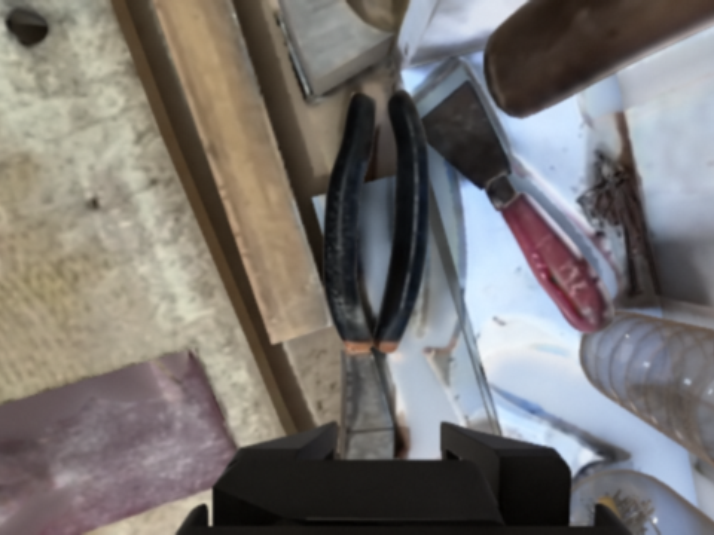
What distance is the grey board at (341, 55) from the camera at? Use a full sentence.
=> The picture puts the grey board at (341, 55) at a depth of 216 millimetres.
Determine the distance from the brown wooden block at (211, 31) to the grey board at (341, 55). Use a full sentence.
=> Going straight from the brown wooden block at (211, 31) to the grey board at (341, 55) covers 70 millimetres.
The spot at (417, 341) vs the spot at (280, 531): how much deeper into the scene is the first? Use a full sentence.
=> Compared with the spot at (280, 531), the spot at (417, 341) is farther from the lens by 165 millimetres.
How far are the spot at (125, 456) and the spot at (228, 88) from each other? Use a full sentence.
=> The real-world distance between the spot at (125, 456) and the spot at (228, 88) is approximately 218 millimetres.
